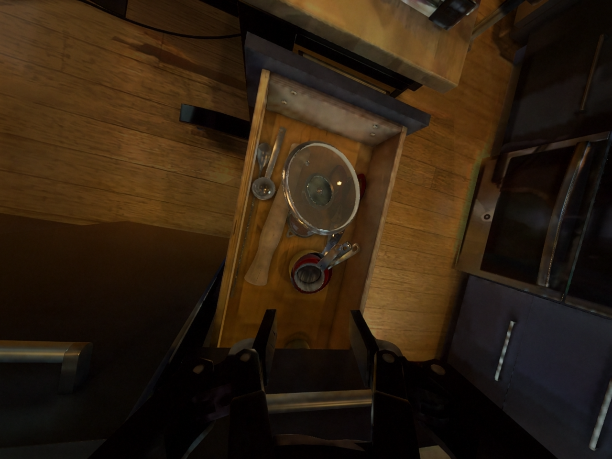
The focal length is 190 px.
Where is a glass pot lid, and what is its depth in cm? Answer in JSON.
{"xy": [319, 195], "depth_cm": 36.9}
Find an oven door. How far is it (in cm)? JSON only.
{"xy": [533, 203], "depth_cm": 96.6}
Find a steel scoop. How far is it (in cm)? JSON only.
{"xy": [261, 187], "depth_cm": 38.1}
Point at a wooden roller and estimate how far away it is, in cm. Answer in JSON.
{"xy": [255, 277], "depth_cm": 35.7}
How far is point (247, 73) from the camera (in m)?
0.300
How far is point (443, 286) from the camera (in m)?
1.351
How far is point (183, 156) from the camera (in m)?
0.861
